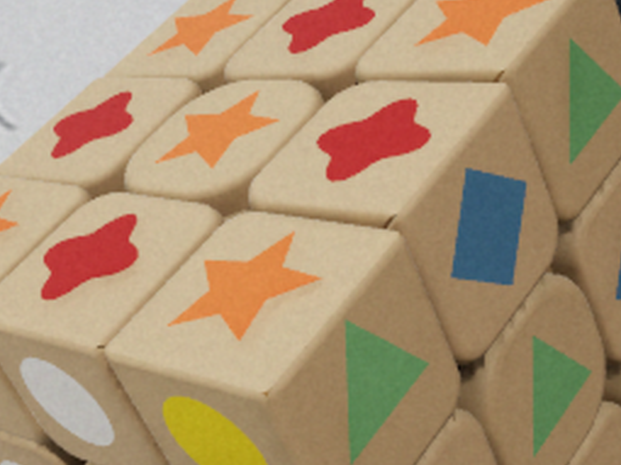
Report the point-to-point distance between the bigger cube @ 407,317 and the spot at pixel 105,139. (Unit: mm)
72 millimetres
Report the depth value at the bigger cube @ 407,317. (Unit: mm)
170 millimetres
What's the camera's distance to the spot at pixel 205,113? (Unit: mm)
213 millimetres
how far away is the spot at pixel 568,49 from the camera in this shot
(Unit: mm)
196 millimetres
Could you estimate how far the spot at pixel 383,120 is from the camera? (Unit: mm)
188 millimetres
